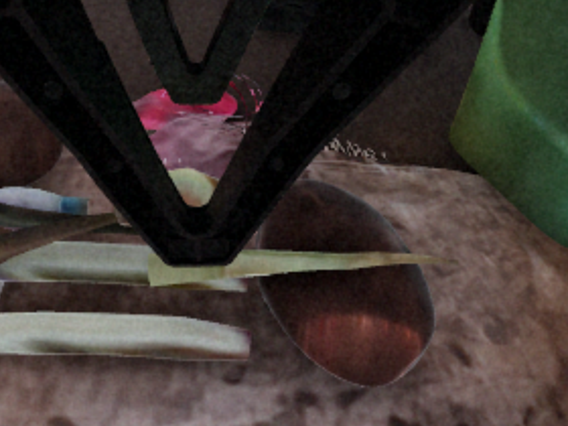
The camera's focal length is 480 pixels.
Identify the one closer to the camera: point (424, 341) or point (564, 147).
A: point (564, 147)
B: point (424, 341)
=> B
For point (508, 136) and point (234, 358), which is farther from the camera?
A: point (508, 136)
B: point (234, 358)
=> A
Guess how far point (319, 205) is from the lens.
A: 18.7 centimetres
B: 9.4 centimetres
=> A
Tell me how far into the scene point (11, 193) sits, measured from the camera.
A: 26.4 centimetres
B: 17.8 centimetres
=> B
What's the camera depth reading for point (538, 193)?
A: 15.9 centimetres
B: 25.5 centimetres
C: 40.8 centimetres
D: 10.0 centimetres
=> B
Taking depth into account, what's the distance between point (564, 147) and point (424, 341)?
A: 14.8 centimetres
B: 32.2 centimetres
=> A
